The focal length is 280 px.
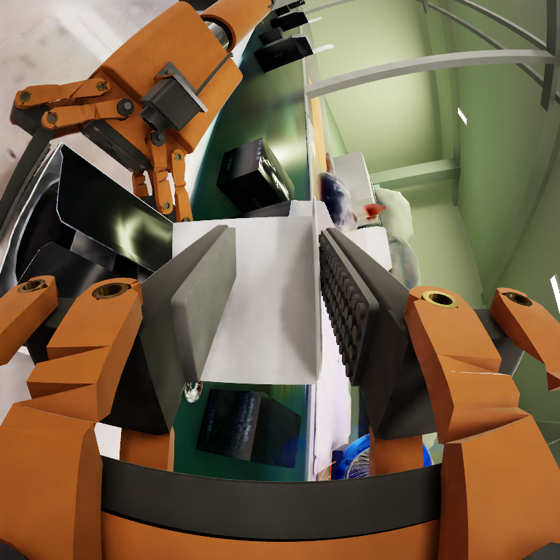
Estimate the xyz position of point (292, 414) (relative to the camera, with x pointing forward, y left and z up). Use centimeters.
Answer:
(32.1, -1.5, -16.5)

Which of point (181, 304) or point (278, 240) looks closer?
point (181, 304)

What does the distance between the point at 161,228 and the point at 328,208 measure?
2.742ft

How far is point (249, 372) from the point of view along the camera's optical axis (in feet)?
0.331

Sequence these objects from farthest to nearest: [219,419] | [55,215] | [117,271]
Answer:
[219,419], [117,271], [55,215]

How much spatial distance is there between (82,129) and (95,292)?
0.495ft

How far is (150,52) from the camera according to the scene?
0.368 feet

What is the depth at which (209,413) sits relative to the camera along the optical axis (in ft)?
0.906

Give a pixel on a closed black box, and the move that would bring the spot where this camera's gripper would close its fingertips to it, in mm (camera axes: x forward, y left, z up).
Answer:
[249,165], offset (247, 39, 143)

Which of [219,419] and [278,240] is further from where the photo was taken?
[219,419]

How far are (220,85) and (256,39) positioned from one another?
2.477ft

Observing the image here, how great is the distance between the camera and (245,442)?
24.0 centimetres

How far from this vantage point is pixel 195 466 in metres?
0.247

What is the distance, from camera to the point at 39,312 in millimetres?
34

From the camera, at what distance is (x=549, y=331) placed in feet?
0.095

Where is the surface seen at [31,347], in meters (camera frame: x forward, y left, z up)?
(0.036, 0.045, -0.012)

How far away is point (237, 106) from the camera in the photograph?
0.466 meters
